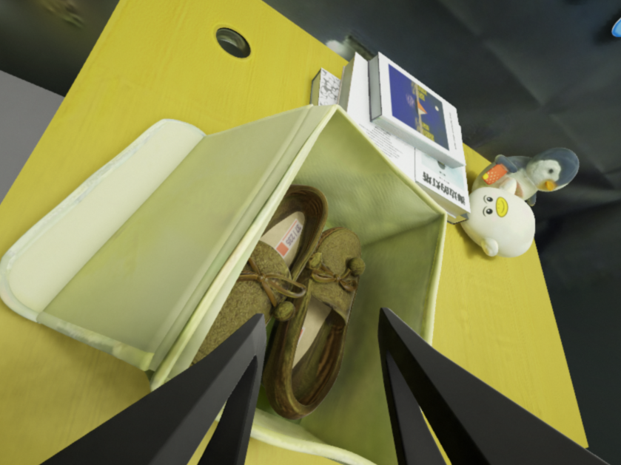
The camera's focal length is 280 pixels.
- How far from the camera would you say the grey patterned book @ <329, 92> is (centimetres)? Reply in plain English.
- The distance from the camera to the grey patterned book @ <329, 92> comes out to 49.9 cm.
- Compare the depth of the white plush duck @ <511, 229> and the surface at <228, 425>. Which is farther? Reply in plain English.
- Looking at the white plush duck @ <511, 229> and the surface at <228, 425>, the one further back is the white plush duck @ <511, 229>.
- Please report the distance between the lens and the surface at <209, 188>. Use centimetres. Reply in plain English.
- The depth of the surface at <209, 188> is 26.1 cm.
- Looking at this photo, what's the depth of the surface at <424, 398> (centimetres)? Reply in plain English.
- The range from the camera to the surface at <424, 398> is 6.2 cm.
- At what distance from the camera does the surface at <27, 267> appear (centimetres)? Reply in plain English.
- From the viewpoint of this photo, the surface at <27, 267> is 24.4 cm away.
